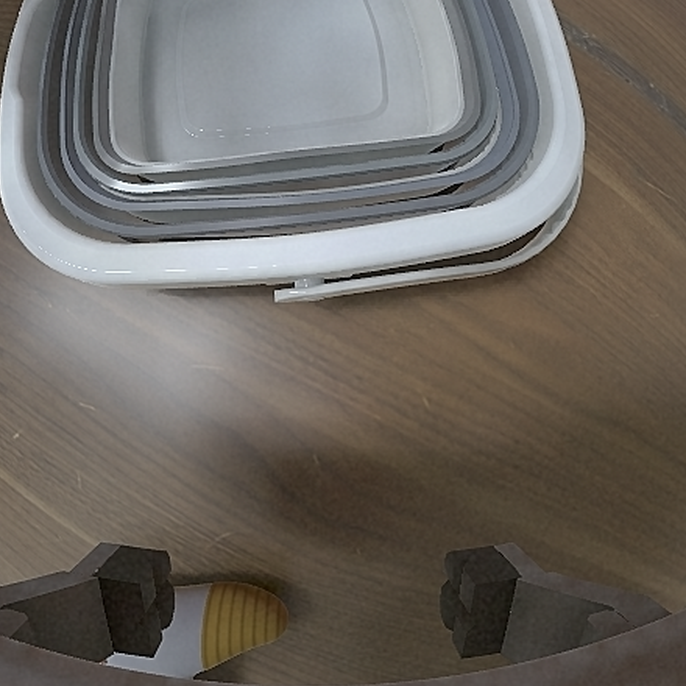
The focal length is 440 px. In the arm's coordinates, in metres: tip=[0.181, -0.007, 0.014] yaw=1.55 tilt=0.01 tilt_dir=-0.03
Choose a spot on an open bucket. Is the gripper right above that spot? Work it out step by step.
Open bucket: pixel (390, 22)
Spot straight below the gripper: (307, 461)
Error right in the picture ~ 0.042 m
Error up in the picture ~ 0.210 m
Picture right, in the arm's axes = (cos(yaw), sin(yaw)) = (cos(1.55), sin(1.55)) = (0.021, 1.000)
Picture up, in the arm's axes = (-sin(yaw), cos(yaw)) = (-1.000, 0.021)
Move = error right * picture right + error up * picture up = 0.042 * (0.021, 1.000) + 0.210 * (-1.000, 0.021) = (-0.209, 0.046) m
Target = tip + move = (0.181, -0.007) + (-0.209, 0.046) = (-0.028, 0.039) m
Length of the move = sqrt((-0.209)**2 + 0.046**2) = 0.214 m
Lined up (within 0.02 m)? 0.214 >= 0.02, so no
